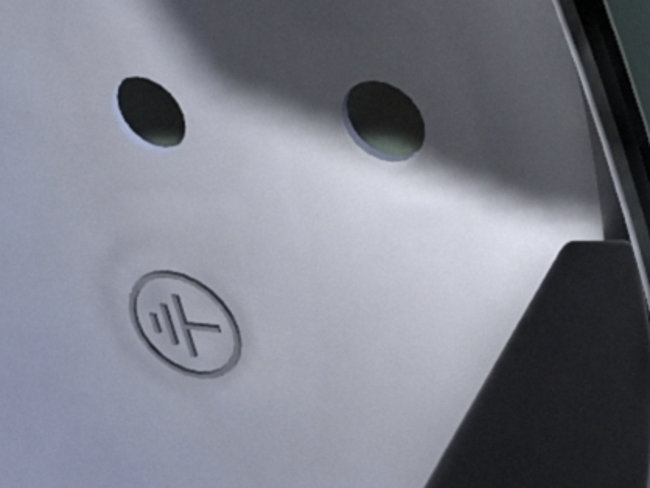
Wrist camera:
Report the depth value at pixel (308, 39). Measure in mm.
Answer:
Pixel (308, 39) appears at a camera distance of 100mm.
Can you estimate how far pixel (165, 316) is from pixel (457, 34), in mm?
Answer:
The direct distance between pixel (457, 34) and pixel (165, 316) works out to 35mm.
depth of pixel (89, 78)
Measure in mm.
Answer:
Measured from the camera, pixel (89, 78) is 111mm away.
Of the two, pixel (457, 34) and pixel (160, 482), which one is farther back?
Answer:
As for pixel (457, 34) and pixel (160, 482), the farther away is pixel (160, 482).
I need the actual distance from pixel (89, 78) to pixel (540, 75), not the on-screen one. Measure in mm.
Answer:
The Euclidean distance from pixel (89, 78) to pixel (540, 75) measures 33mm.
